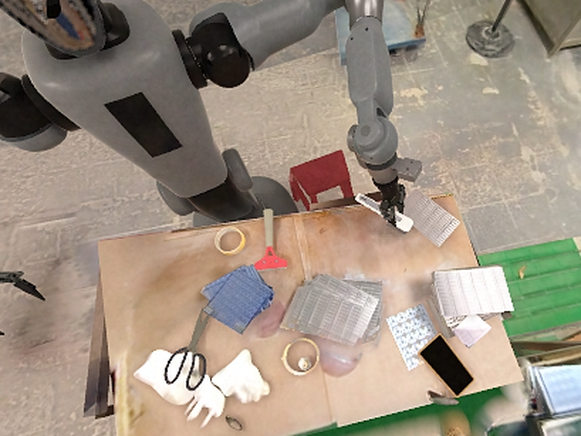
Give an estimate of the distance between the red stool @ (x=318, y=181) and the surface at (x=381, y=57). Report lengths in centimetres. Return JSON.
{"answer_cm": 77.5}
Relative to the camera, is the surface at (x=452, y=381) farther off than the red stool @ (x=318, y=181)? Return JSON.
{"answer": false}
How far off is the surface at (x=203, y=74) from whoever took this picture? Report lengths in centimetres. Return JSON.
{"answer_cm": 69.7}
